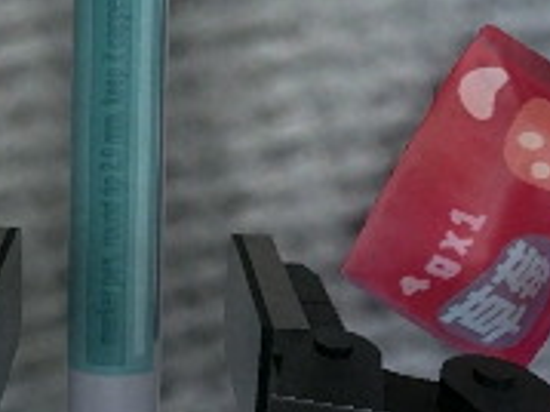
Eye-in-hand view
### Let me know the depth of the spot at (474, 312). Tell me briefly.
Somewhere near 17.2 centimeters.

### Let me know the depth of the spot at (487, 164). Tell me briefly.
Somewhere near 16.9 centimeters.

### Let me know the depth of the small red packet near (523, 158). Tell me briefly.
Somewhere near 16.9 centimeters.

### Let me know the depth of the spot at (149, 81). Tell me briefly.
Somewhere near 15.0 centimeters.

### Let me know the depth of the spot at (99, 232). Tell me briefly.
Somewhere near 15.0 centimeters.

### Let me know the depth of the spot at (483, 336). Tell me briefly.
Somewhere near 17.4 centimeters.

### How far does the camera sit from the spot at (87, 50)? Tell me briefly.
Roughly 14.8 centimeters from the viewpoint.

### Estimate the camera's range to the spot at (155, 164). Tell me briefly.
Depth: 15.3 centimeters.

